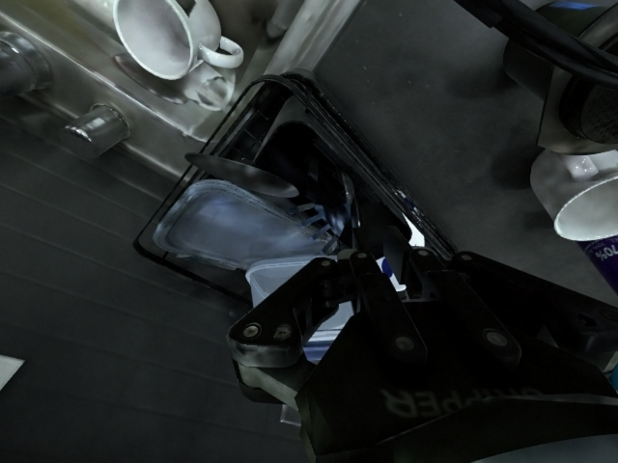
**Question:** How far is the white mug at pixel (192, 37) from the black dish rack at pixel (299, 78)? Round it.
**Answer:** Around 16 cm.

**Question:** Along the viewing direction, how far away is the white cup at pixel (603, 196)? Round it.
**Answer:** The white cup at pixel (603, 196) sits about 28 cm away.

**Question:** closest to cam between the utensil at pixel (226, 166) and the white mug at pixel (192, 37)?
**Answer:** the utensil

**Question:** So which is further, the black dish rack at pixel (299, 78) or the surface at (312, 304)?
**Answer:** The black dish rack at pixel (299, 78) is more distant.

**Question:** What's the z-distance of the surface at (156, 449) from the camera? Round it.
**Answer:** I'd say 31 cm.

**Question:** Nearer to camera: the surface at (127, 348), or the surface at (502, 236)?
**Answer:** Looks like the surface at (127, 348).

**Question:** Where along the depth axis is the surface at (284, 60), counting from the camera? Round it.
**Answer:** Roughly 28 cm.

